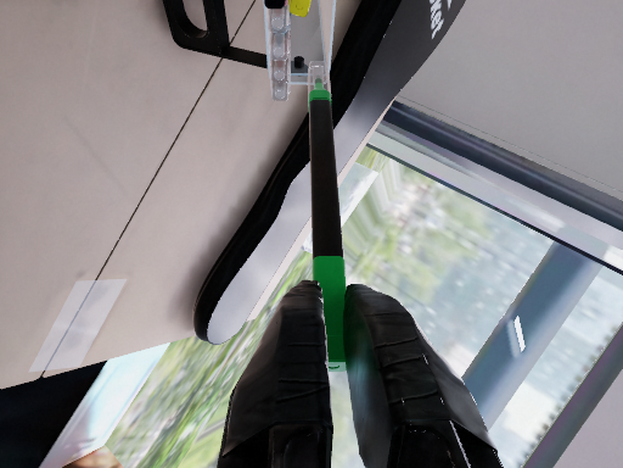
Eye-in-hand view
The black green pen at (331,265) is at a depth of 0.112 m.
The spot at pixel (6,421) is at a depth of 0.951 m.
The spot at pixel (293,346) is at a depth of 0.065 m.
The spot at pixel (125,182) is at a depth of 0.283 m.
The spot at pixel (15,379) is at a depth of 0.301 m.
The spot at pixel (4,355) is at a depth of 0.280 m.
Looking at the spot at pixel (27,31) and the spot at pixel (348,118), the one further back is the spot at pixel (348,118).
The vector from the spot at pixel (27,31) to the black green pen at (331,265) has a length of 0.199 m.
